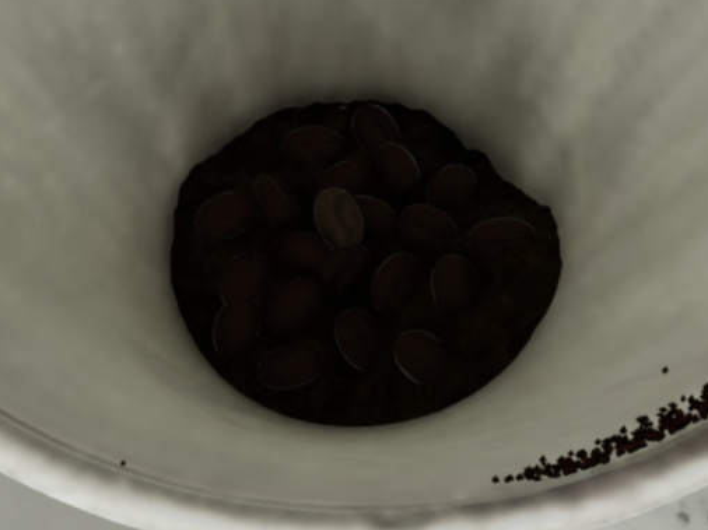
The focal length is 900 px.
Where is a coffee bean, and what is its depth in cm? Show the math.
Location: (339, 211)
Endpoints: (328, 188), (347, 246)
Span in pixels = sqrt((347 - 328)**2 + (246 - 188)**2) = 61 px
Physical span ~ 1.0 cm
Distance = focal length * physical span / span in pixels = 900 * 1.0 / 61 = 14.8 cm
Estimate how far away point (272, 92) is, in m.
0.16
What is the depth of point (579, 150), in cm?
12.9
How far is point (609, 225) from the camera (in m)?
0.12
